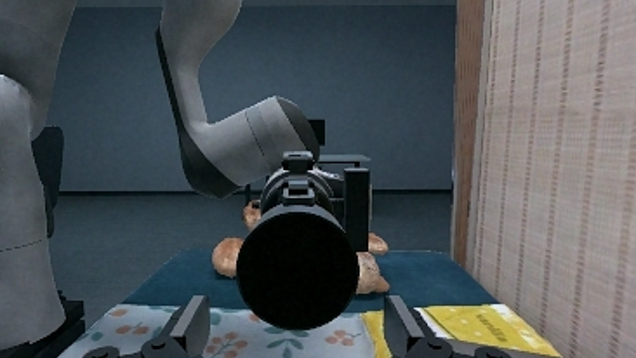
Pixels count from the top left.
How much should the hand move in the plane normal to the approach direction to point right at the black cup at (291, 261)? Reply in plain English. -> It's 0.2 inches left and 0.7 inches down.
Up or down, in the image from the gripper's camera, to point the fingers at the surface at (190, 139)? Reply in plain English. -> Camera frame says up.
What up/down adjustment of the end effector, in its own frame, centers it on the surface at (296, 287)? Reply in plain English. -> Move 1.3 inches down.
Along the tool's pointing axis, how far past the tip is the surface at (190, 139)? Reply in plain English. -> Around 11.8 inches to go.
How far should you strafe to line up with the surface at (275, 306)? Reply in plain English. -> That's 0.6 inches left.
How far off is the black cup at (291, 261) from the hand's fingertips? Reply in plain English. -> That's about 4.4 inches.
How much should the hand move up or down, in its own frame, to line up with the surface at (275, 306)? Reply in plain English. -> Move 1.3 inches down.
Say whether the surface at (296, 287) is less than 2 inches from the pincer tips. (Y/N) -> N
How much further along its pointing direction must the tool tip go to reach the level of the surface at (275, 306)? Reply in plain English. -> About 2.5 inches.
